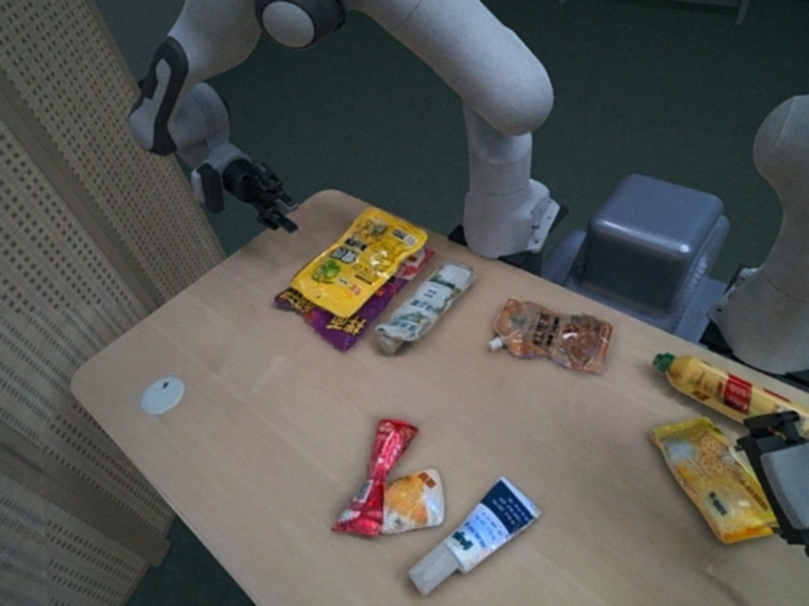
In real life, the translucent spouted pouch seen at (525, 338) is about 18.7 cm long.
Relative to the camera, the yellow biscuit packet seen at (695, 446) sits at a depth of 70.2 cm.
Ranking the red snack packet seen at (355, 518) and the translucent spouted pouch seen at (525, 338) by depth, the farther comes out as the translucent spouted pouch.
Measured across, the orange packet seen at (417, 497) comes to 8.4 cm.
